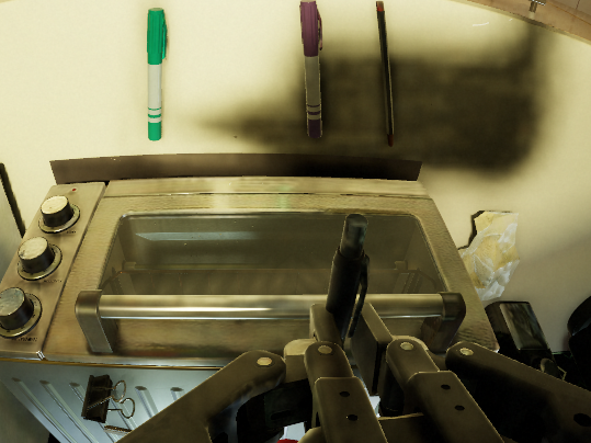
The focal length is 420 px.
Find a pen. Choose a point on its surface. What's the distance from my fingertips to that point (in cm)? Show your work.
Where the fingertips would meet: at (337, 325), depth ≈ 17.0 cm
Pen: at (348, 275), depth ≈ 13.8 cm
Ahead = object depth - fingertip depth = 13.8 - 17.0 = -3.2 cm
Right of the fingertips ≈ -0.2 cm
Down from the fingertips ≈ -2.0 cm
Total distance = √(ahead² + right² + down²) = √((-3.2)² + (-0.2)² + (-2.0)²) = 3.8 cm
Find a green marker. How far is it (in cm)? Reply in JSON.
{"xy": [158, 41], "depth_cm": 33.6}
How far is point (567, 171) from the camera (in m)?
0.458
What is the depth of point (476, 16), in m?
0.325
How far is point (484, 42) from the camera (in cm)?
34.4
